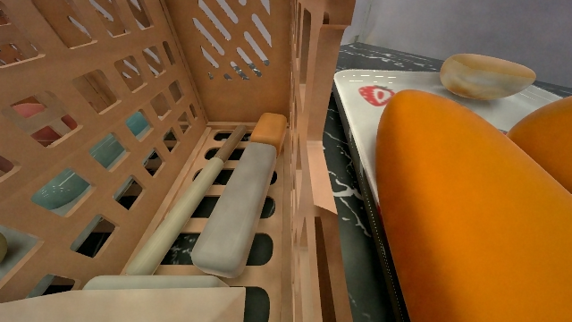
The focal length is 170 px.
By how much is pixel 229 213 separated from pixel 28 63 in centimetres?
7.8

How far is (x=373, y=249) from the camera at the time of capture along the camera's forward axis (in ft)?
0.306

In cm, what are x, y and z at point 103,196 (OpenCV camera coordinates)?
(-7.5, 1.5, 7.0)

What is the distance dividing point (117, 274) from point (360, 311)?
0.110 metres

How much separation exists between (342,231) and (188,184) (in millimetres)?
105

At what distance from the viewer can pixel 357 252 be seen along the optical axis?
92mm

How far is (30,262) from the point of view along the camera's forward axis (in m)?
0.050

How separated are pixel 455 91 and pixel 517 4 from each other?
0.901ft

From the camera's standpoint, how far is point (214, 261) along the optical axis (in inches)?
2.63

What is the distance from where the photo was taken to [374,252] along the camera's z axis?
0.092m

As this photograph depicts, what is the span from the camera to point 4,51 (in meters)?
0.122

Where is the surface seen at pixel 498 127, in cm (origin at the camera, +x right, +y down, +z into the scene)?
(21.6, -3.4, 17.2)

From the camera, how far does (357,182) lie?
12.6cm

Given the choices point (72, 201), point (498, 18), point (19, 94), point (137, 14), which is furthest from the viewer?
point (498, 18)

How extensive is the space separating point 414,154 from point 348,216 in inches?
2.06

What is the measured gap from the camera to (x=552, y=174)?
8.0cm

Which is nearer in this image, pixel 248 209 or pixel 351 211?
pixel 248 209

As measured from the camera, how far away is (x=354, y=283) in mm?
82

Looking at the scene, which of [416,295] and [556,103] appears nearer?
[416,295]

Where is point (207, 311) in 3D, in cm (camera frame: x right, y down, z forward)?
(-1.4, 2.7, 3.1)

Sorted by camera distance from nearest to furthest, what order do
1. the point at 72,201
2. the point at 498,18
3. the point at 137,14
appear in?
the point at 72,201, the point at 137,14, the point at 498,18

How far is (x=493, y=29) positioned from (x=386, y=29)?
210mm

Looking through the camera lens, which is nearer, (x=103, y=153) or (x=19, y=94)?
(x=19, y=94)
